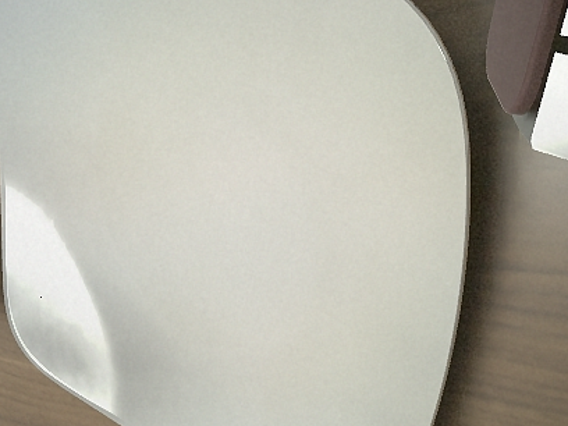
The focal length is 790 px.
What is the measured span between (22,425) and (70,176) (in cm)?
19.1

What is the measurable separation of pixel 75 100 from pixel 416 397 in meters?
0.169

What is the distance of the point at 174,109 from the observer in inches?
10.75

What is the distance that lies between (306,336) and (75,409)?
0.596 feet

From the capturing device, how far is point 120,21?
0.270 metres

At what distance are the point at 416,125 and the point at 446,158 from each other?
0.45 inches

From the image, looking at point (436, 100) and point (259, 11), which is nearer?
point (436, 100)

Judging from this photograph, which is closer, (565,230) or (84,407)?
(565,230)

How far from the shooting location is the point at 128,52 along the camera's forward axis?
0.904ft

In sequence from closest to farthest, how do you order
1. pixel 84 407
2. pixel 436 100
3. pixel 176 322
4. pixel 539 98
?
pixel 539 98
pixel 436 100
pixel 176 322
pixel 84 407

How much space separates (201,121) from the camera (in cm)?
26.7

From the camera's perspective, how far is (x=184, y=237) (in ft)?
0.957

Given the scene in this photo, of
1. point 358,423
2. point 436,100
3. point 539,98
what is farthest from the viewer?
point 358,423

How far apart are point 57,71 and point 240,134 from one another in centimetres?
8.8

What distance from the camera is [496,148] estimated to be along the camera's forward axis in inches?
8.27

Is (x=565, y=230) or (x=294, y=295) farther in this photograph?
(x=294, y=295)

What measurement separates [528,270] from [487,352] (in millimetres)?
31

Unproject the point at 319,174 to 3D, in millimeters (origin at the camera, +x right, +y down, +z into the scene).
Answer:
(11, -12, 241)

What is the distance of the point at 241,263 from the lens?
27.7cm

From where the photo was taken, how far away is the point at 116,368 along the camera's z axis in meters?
0.333

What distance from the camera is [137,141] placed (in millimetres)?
291

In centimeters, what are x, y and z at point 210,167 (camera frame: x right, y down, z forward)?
(-2.5, -1.6, 27.1)

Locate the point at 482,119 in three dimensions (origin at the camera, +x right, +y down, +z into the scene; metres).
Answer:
(0.052, -0.025, 0.210)
